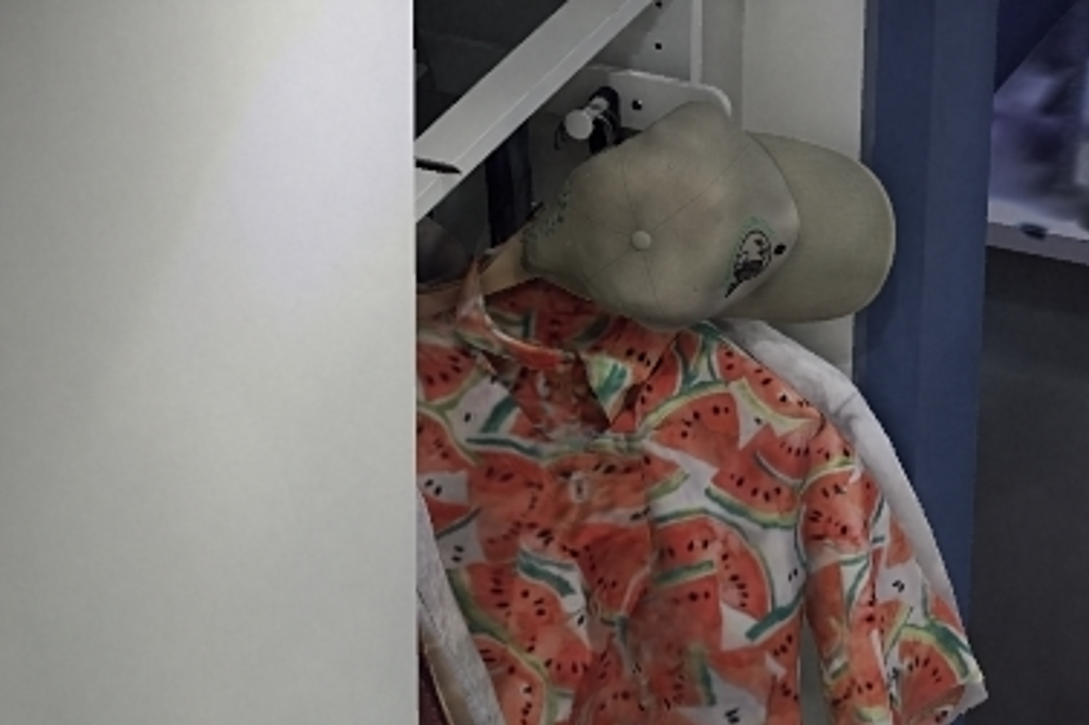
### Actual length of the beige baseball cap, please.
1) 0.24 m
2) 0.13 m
1) 0.24 m

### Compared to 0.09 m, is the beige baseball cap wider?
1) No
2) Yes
2) Yes

